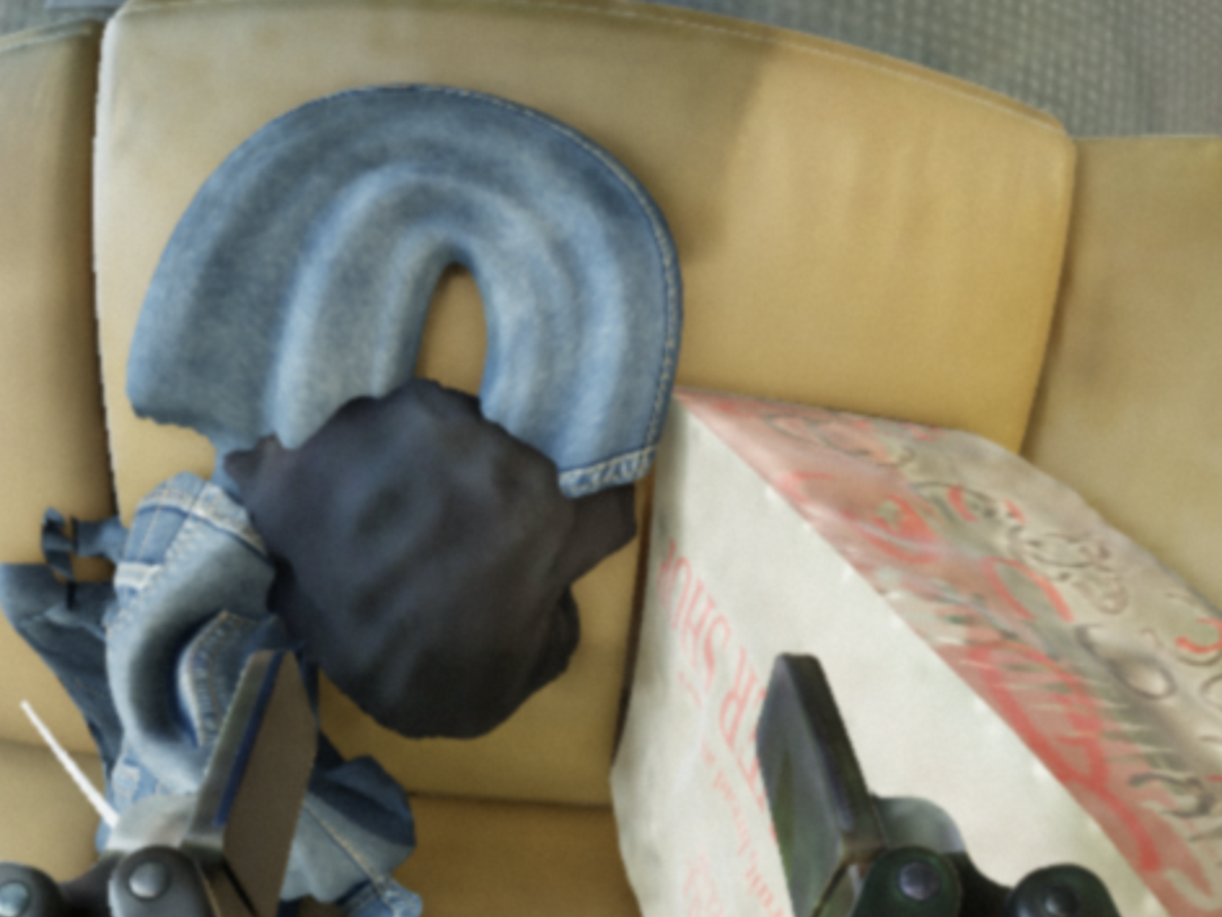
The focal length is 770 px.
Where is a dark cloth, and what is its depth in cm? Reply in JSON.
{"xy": [371, 566], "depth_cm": 33.4}
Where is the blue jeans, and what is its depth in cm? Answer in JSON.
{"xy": [234, 348], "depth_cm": 32.6}
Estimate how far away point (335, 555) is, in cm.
33.9
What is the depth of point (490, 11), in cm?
31.4
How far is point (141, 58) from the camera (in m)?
0.31
